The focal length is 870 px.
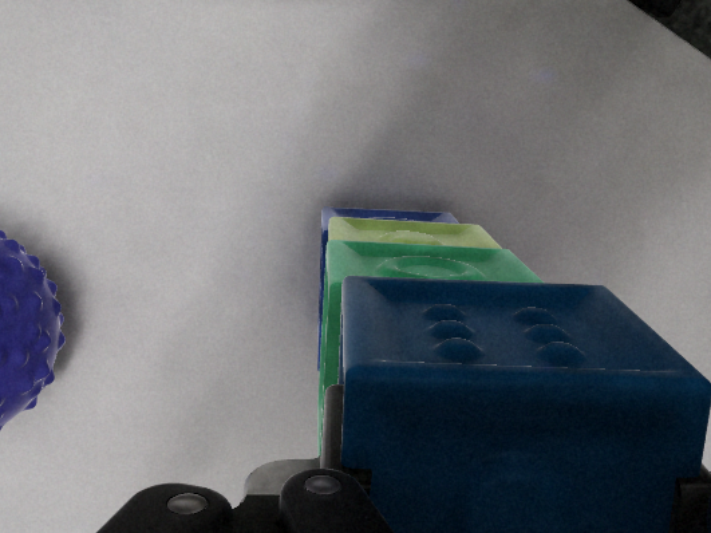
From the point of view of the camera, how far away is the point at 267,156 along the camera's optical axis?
353mm

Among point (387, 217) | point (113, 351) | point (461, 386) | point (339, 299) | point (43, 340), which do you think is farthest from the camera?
point (113, 351)

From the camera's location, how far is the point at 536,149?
357 mm

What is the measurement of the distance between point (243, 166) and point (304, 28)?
6.0cm

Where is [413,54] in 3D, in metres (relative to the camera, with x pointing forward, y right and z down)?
(0.346, 0.023, -0.084)

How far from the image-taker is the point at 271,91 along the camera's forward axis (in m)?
0.347

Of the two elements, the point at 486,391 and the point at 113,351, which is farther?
the point at 113,351

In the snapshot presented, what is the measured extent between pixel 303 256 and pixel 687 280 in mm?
163

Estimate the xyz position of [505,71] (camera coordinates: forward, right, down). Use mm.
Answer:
(349, 60, -78)

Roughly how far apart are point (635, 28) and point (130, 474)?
0.931 feet

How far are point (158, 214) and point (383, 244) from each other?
14.0cm

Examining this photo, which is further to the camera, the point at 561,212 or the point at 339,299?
the point at 561,212

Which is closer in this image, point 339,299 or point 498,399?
point 498,399

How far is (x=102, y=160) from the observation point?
1.150ft

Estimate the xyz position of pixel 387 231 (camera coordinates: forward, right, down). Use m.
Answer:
(0.297, 0.011, -0.012)

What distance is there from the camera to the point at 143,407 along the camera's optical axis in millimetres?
375

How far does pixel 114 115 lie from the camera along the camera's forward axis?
347 millimetres

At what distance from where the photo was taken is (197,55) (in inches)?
13.50

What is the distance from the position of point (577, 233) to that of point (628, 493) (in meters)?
0.241

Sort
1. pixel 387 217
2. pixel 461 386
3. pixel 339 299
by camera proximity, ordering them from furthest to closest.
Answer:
pixel 387 217
pixel 339 299
pixel 461 386

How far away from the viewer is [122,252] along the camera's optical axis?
360 mm

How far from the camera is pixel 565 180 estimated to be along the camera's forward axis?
0.360m
